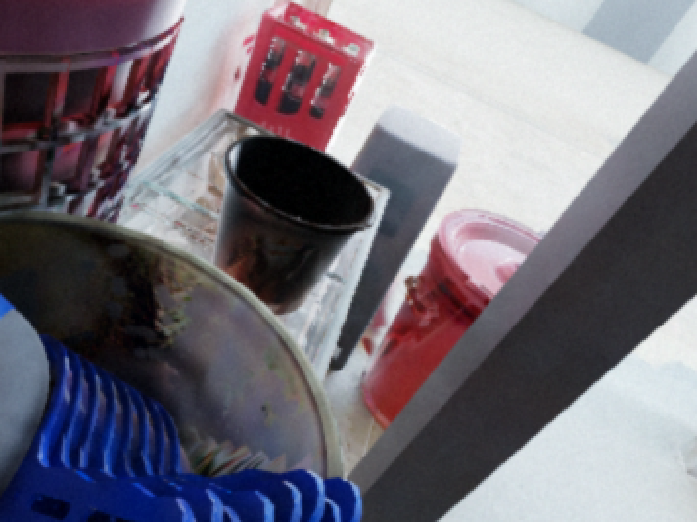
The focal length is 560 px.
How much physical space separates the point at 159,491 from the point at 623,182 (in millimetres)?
681

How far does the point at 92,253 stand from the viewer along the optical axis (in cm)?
30.7

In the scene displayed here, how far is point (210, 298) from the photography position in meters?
0.32

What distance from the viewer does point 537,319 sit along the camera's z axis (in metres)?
0.78

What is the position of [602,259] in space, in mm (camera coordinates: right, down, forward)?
(302, 1, 722)

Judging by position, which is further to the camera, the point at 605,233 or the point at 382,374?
the point at 382,374

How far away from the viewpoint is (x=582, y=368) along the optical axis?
2.647ft

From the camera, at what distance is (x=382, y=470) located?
3.364 feet

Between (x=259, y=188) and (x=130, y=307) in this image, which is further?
(x=259, y=188)

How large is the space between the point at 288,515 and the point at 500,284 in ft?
4.81

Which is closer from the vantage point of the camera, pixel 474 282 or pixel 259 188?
pixel 259 188

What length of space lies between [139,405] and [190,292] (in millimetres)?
71

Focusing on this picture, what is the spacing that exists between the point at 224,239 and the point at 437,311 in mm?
816

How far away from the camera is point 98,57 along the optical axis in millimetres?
259

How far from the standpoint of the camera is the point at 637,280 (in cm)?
72.6

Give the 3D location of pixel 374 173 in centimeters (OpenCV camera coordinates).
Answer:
(6.4, -23.2, 154.6)

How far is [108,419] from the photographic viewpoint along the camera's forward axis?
0.25m
